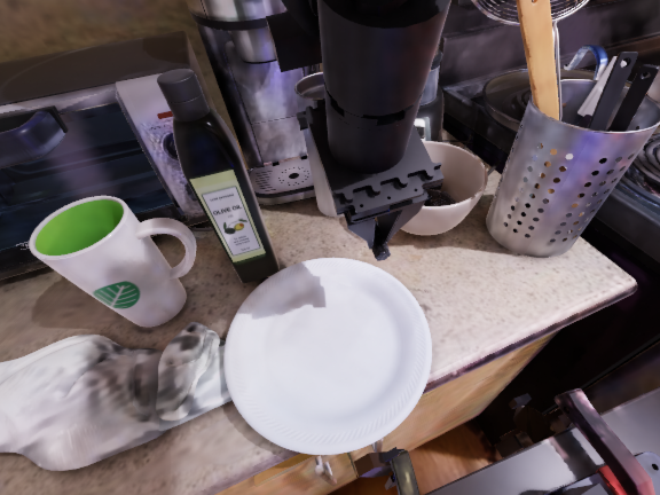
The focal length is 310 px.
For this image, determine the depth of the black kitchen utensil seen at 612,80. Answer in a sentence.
It's about 11.1 inches away.
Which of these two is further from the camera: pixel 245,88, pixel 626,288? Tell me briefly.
Farther: pixel 245,88
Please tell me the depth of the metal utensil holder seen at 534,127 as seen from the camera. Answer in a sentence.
The depth is 12.3 inches.
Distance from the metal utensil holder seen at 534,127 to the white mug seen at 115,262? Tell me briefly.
Around 17.3 inches, point to point.
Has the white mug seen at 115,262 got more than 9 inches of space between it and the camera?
Yes
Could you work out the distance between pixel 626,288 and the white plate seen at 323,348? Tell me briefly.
Best guess: 14.7 inches.
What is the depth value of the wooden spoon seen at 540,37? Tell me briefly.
11.3 inches, roughly.
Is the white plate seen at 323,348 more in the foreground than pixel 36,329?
Yes
